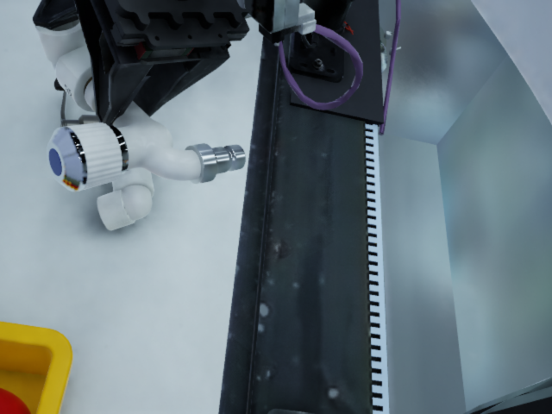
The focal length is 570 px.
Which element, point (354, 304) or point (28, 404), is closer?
point (28, 404)

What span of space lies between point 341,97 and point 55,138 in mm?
290

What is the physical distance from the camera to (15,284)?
491 millimetres

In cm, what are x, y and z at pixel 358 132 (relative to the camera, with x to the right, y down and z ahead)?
(9.9, -9.0, 68.3)

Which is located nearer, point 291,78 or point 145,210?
point 145,210

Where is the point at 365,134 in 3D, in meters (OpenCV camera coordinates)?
(0.107, -0.087, 0.684)

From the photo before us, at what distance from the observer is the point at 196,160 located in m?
0.33

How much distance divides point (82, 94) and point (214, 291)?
0.776 ft

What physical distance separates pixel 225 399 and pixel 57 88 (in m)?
0.29

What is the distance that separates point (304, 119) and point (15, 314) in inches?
14.71

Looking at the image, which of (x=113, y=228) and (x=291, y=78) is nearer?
(x=113, y=228)

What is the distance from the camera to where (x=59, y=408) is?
0.39 meters

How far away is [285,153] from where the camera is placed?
0.64 meters

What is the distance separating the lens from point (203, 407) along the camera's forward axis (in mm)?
476

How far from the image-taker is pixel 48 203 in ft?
1.76

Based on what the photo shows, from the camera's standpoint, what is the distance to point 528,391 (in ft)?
0.42

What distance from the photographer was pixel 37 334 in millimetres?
413
